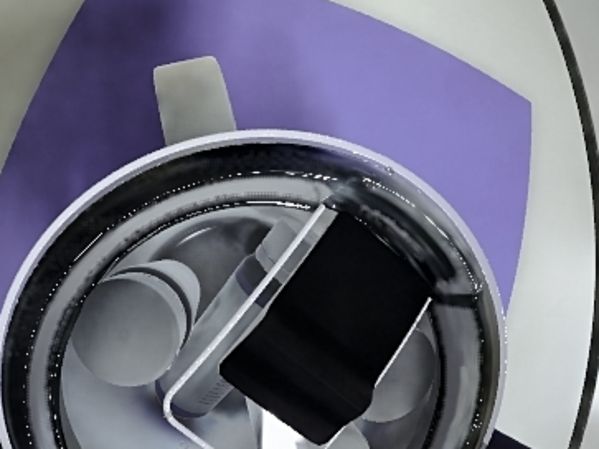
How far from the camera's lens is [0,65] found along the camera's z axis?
13.0 cm

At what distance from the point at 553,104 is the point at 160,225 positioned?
0.263 m

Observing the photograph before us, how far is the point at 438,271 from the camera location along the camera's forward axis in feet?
0.208

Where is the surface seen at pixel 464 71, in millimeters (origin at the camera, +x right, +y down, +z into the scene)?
(97, -81, 185)

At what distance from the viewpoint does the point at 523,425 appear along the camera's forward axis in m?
0.186

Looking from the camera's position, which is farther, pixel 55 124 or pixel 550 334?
pixel 550 334

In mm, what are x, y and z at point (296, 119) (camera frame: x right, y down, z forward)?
(-1, -46, 159)

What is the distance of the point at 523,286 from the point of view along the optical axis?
7.41 inches

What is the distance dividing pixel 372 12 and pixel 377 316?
0.176 metres

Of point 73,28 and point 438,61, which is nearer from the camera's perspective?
point 73,28

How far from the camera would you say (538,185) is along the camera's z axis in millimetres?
197

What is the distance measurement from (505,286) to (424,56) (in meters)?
0.127

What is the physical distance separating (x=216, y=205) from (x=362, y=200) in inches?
0.94

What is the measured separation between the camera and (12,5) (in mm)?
132

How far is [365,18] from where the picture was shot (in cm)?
17.3

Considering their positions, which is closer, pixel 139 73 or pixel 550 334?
pixel 139 73

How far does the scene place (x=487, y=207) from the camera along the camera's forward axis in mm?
181
